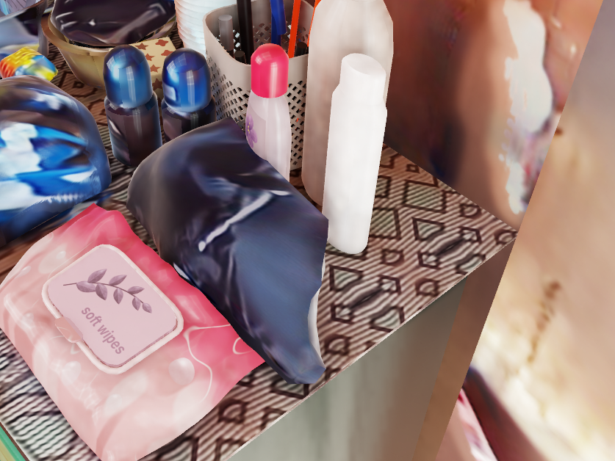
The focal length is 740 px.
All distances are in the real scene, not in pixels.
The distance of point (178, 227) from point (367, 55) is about 17.4 cm.
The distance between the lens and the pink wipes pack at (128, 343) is 45.6 cm.
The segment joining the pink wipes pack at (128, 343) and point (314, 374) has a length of 11.7 cm.
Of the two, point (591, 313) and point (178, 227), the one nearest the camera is point (591, 313).
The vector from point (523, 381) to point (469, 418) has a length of 8.2 cm.
